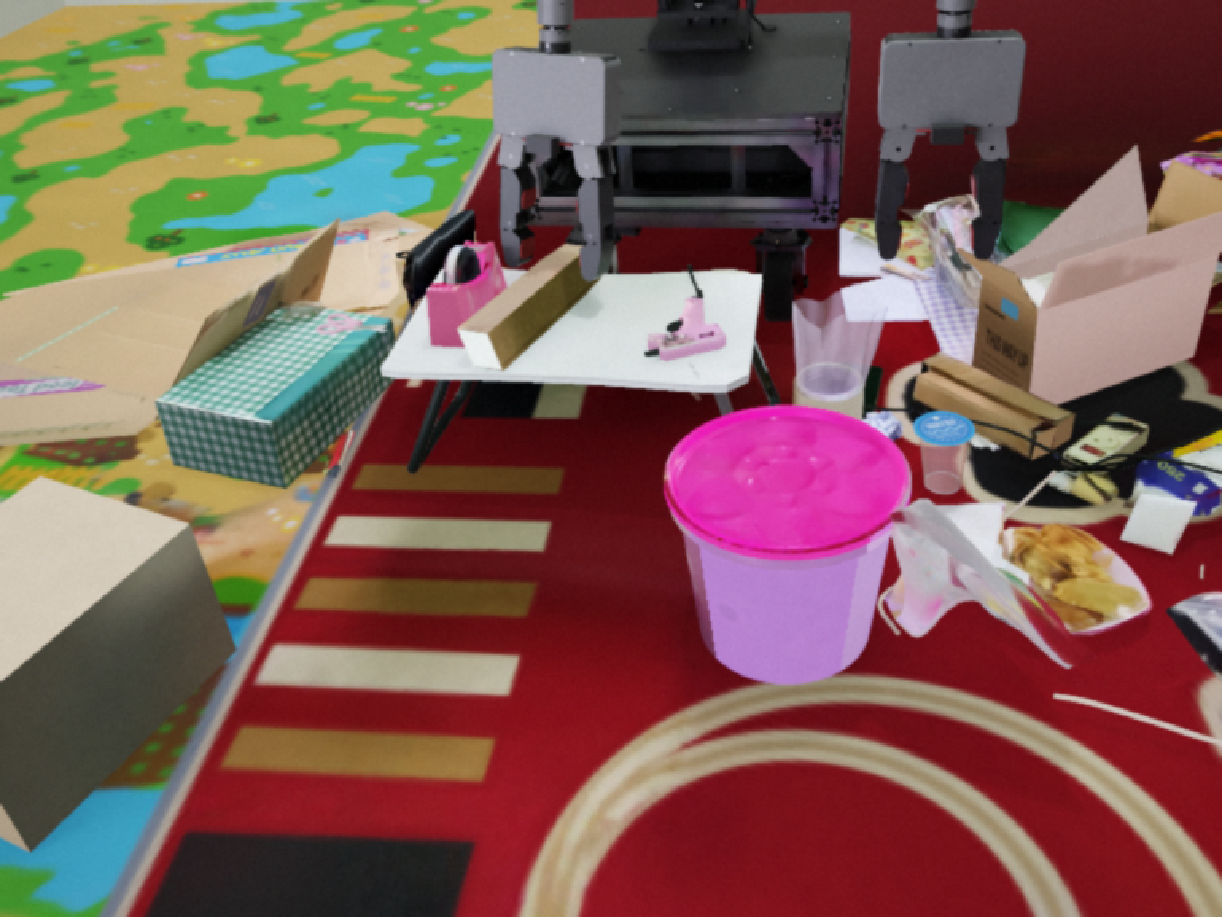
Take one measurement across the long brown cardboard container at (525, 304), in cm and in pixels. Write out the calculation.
True size ≈ 8.2 cm
Edge pixels: (510, 285), (547, 330)
Size in pixels = √((547 - 510)² + (330 - 285)²) = 58 px
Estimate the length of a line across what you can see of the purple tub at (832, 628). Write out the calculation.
True size ≈ 20.4 cm
Edge pixels: (693, 596), (873, 610)
Size in pixels = √((873 - 693)² + (610 - 596)²) = 181 px
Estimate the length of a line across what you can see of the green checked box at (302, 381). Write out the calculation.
True size ≈ 39.6 cm
Edge pixels: (189, 467), (389, 317)
Size in pixels = √((389 - 189)² + (467 - 317)²) = 250 px
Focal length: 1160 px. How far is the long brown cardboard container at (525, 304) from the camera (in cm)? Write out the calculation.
Distance = focal length × true size / size in pixels = 1160 × 8.2 / 58 = 164.0 cm
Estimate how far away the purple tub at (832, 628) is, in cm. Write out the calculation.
Distance = focal length × true size / size in pixels = 1160 × 20.4 / 181 = 130.7 cm
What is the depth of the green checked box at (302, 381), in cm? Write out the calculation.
Distance = focal length × true size / size in pixels = 1160 × 39.6 / 250 = 183.7 cm
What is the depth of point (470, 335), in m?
1.558
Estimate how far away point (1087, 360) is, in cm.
174.6
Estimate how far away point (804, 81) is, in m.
1.828
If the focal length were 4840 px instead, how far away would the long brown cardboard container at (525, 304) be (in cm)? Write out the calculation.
Distance = focal length × true size / size in pixels = 4840 × 8.2 / 58 = 684.3 cm
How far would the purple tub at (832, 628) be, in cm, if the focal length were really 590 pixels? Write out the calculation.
Distance = focal length × true size / size in pixels = 590 × 20.4 / 181 = 66.5 cm
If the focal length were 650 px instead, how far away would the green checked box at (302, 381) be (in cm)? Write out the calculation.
Distance = focal length × true size / size in pixels = 650 × 39.6 / 250 = 103.0 cm
